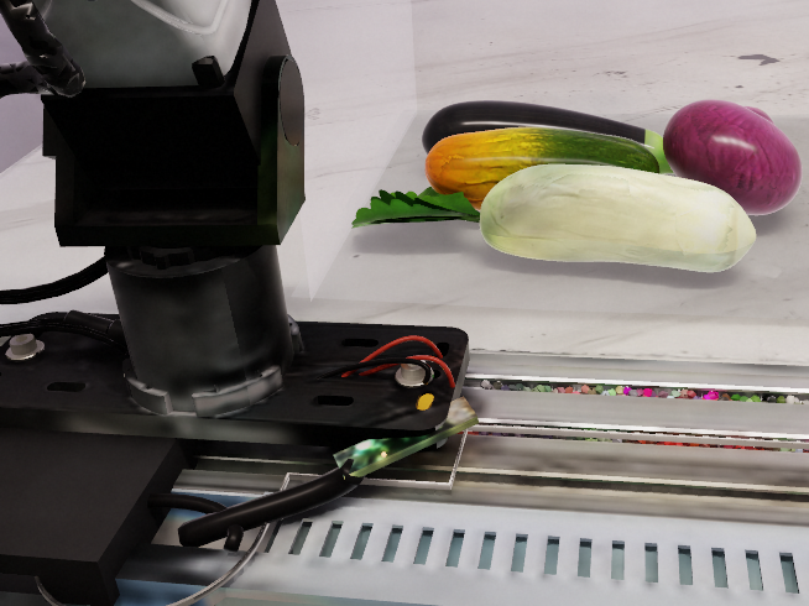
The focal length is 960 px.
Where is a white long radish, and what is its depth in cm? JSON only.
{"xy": [671, 219], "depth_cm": 44.8}
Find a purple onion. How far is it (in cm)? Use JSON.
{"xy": [768, 184], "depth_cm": 48.2}
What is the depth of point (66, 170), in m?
0.346
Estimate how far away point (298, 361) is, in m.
0.390
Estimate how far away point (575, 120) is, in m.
0.564
